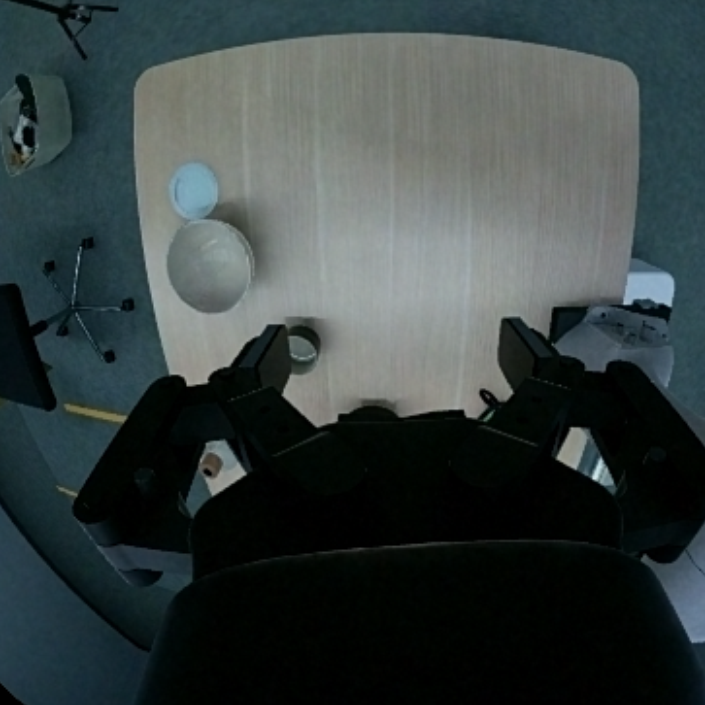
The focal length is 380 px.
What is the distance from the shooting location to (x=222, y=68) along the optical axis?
355 millimetres

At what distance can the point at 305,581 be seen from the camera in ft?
0.092

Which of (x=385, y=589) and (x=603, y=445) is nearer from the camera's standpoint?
(x=385, y=589)

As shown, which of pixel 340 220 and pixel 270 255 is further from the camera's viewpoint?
pixel 270 255

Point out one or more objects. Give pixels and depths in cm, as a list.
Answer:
- pale blue round coaster (189, 202): 43.7 cm
- office chair (0, 354): 92.9 cm
- white bowl (204, 282): 46.8 cm
- bin (32, 117): 78.1 cm
- black tripod (109, 8): 78.7 cm

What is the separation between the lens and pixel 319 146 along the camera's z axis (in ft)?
1.293

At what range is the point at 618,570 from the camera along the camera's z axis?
1.03 inches

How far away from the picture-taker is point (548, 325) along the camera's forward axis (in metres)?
0.468

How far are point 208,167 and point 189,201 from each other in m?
0.051

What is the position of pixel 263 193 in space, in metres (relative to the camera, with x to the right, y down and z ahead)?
(-0.113, -0.192, 0.426)

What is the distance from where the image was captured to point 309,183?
416 mm

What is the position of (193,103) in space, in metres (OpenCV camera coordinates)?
(-0.214, -0.305, 0.378)

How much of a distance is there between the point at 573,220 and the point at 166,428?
0.488m

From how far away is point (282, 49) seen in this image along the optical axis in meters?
0.340

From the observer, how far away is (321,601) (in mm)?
26

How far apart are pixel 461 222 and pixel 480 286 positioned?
0.285 feet

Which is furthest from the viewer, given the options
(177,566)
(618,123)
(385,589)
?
(618,123)

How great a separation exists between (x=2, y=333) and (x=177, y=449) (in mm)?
1361
